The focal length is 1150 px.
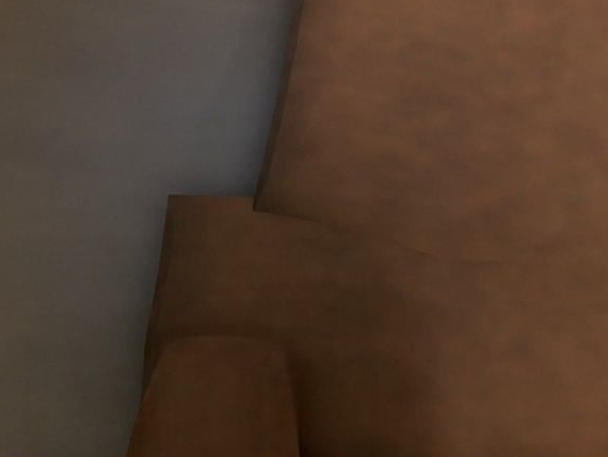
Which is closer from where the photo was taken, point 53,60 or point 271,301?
point 271,301

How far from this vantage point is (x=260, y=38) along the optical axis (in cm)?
13.9

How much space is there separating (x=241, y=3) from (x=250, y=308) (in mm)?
53

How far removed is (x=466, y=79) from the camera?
12.4 centimetres

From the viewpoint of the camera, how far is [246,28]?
140 mm

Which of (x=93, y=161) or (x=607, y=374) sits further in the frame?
(x=93, y=161)

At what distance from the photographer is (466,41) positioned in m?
0.125

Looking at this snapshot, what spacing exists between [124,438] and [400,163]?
0.141 feet

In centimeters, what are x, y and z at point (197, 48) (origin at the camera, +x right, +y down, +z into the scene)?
(-1.3, -2.2, 13.9)

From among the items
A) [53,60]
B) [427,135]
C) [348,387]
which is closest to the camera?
[348,387]

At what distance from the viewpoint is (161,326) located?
3.83 inches

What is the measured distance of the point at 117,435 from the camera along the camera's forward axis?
0.126 meters

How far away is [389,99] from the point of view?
0.399 feet

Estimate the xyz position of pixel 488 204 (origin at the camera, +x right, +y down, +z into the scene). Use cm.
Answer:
(1.8, -0.2, 11.5)

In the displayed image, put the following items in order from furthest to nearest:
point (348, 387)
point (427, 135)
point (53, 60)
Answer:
point (53, 60)
point (427, 135)
point (348, 387)

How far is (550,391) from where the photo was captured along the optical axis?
0.357 ft

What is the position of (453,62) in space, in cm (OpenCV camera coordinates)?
(1.6, -1.8, 12.4)

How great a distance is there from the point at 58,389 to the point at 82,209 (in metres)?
0.021

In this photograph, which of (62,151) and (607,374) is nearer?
(607,374)

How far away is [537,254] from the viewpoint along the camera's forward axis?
0.376 feet

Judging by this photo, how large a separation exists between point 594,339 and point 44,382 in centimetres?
6.0

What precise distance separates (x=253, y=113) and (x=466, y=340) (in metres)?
0.043

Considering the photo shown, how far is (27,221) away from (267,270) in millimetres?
41
